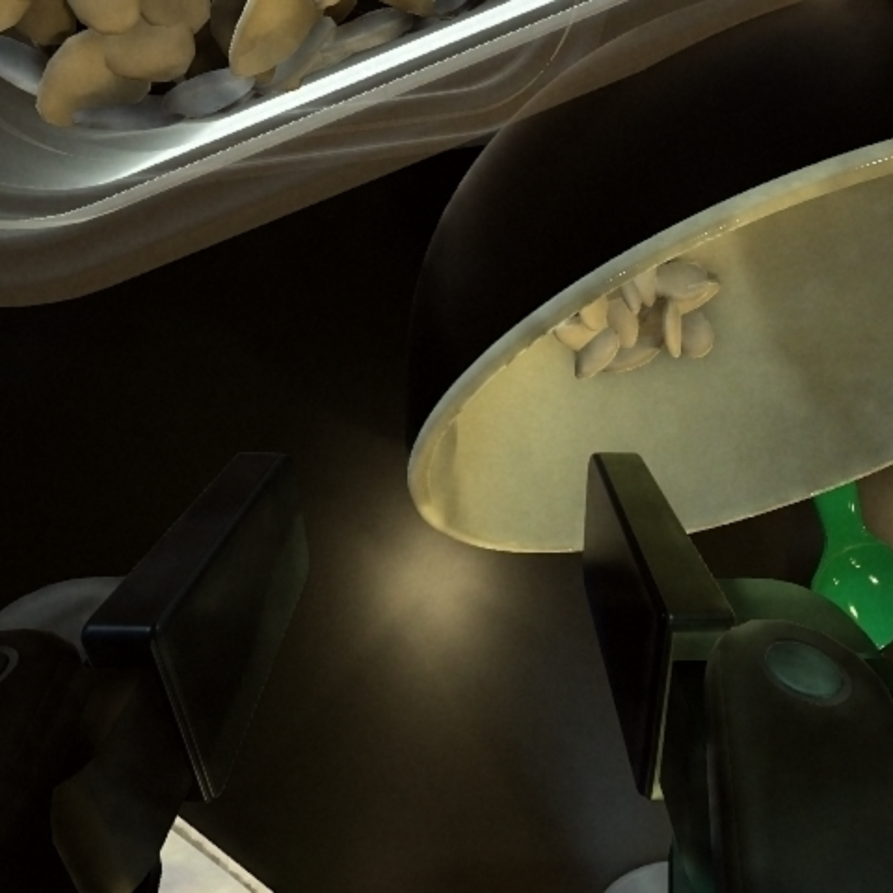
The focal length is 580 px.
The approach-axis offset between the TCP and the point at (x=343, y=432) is 3 inches.
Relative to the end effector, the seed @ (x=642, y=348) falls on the right.
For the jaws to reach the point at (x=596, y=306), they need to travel 1 inch right, 1 inch up and 2 inches forward.
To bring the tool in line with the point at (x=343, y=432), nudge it left.
